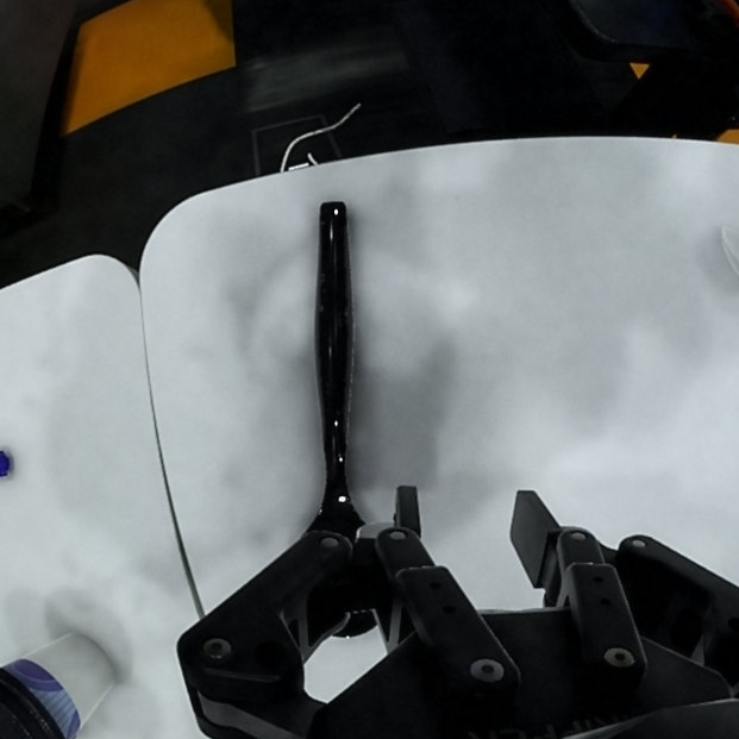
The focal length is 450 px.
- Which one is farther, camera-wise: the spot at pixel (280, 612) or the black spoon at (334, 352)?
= black spoon at (334, 352)
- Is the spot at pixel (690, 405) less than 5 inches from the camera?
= No
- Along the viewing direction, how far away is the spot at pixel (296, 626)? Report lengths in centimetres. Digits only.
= 9.1
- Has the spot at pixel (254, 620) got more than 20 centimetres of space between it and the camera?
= No
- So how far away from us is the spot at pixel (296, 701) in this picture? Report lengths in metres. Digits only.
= 0.066
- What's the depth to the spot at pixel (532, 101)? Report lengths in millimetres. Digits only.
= 889
